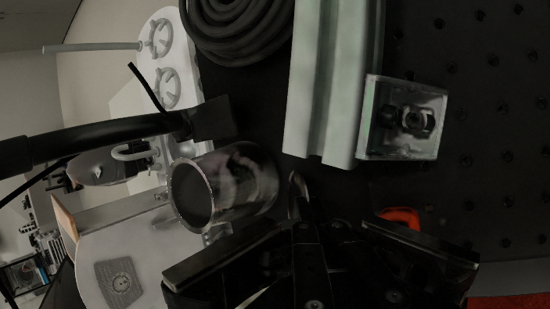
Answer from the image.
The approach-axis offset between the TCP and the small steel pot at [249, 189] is 0.017 m.
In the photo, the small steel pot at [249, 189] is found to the left of the gripper.
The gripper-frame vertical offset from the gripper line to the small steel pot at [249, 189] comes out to 0.008 m up.
